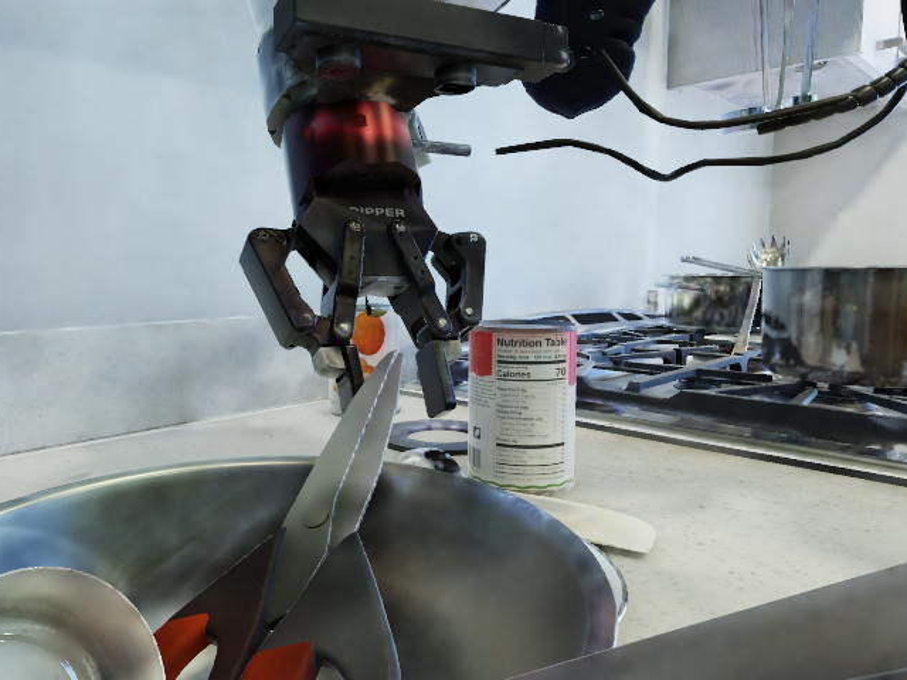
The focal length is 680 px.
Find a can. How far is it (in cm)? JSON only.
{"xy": [544, 352], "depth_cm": 44.4}
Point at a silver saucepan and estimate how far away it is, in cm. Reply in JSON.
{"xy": [838, 320], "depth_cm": 58.8}
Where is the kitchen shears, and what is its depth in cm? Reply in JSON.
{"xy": [326, 574], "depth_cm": 21.6}
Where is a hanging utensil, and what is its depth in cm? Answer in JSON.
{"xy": [767, 75], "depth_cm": 118.2}
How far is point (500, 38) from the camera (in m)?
0.33
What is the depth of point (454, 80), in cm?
33.4
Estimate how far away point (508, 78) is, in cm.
35.6
